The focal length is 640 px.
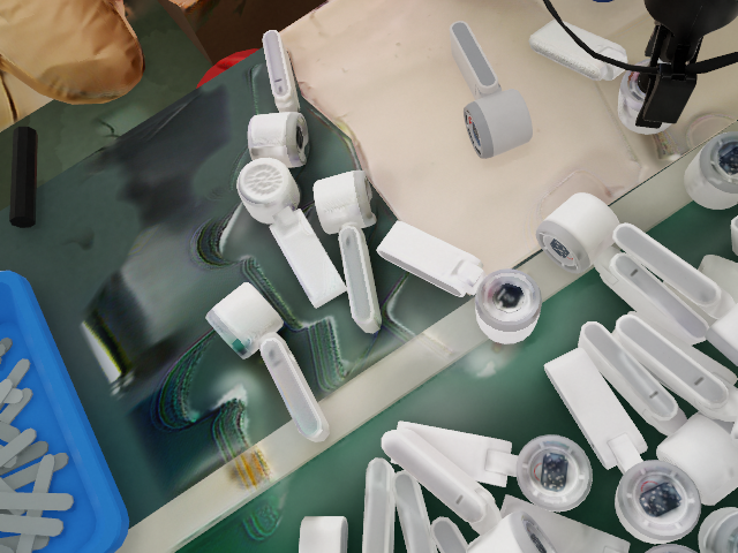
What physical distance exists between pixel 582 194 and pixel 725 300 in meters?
0.15

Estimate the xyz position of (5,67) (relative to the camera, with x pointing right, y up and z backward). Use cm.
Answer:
(-92.5, 53.2, -161.9)

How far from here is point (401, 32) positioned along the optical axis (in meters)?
0.74

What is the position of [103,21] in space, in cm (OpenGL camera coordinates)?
(-68.6, 65.9, -164.2)

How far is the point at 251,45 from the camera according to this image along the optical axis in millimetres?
1708

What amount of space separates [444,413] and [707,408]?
0.21m

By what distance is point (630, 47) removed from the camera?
0.68 metres

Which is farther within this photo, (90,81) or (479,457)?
(90,81)

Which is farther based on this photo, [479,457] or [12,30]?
[12,30]

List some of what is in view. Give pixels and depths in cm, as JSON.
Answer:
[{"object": "white gadget", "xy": [546, 482], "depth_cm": 50.2}]

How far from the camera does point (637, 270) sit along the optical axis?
1.817 ft

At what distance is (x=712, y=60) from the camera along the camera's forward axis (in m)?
0.49

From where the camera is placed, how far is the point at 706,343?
22.42 inches

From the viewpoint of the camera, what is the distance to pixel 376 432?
589 mm

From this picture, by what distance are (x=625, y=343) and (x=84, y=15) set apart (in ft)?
5.30

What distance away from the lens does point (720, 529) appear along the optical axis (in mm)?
472

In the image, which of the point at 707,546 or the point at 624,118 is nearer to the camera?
the point at 707,546

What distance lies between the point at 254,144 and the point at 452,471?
38.4 cm
